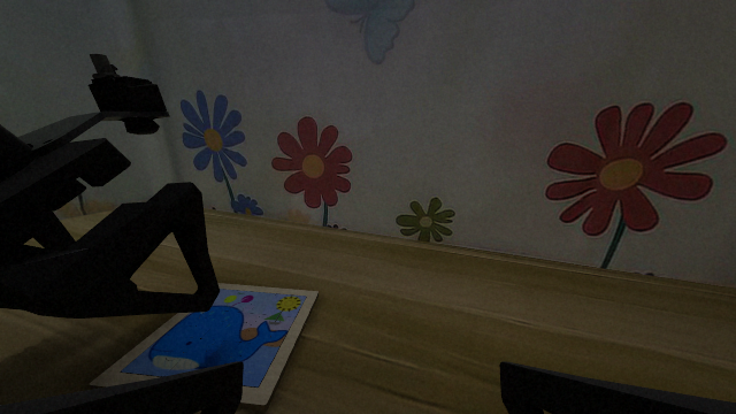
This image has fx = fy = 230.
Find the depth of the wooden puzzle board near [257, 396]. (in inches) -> Roughly 5.4 inches.
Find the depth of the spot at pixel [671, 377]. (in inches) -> Roughly 6.6 inches.
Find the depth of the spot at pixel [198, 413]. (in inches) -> Roughly 5.2 inches.
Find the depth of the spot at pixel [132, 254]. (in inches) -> Roughly 3.7 inches.
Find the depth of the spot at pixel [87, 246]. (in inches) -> Roughly 3.5 inches.
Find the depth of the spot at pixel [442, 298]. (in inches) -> Roughly 9.6 inches.
